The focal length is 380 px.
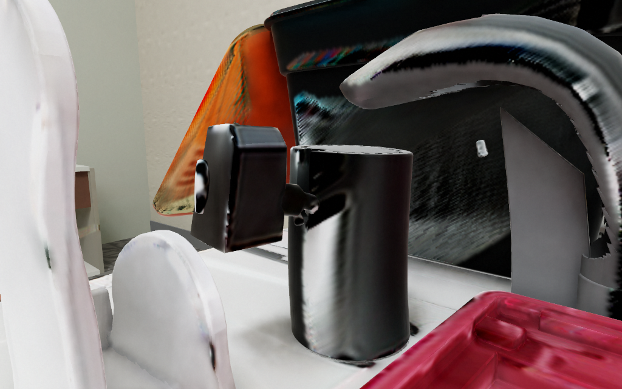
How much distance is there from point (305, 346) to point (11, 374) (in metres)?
0.091

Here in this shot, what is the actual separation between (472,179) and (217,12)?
166.0cm

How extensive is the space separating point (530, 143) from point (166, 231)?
0.135m

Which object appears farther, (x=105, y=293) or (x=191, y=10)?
(x=191, y=10)

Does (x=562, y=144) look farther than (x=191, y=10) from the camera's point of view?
No

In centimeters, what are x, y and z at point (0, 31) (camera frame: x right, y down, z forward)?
(-6.0, -3.1, 7.4)

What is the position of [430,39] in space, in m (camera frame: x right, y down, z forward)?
(0.046, -0.060, 0.148)

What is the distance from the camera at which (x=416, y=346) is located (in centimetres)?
9.8

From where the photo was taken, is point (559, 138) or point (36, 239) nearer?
point (36, 239)

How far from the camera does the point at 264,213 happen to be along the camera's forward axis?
0.109 meters

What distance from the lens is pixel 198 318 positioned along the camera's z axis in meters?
0.088

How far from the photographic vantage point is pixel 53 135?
0.209 feet

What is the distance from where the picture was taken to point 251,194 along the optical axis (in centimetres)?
10.4

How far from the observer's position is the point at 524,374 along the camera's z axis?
0.104 meters

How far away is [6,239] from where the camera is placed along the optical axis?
3.39 inches

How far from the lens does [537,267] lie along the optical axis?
0.151 metres

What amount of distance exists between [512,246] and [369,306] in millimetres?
73
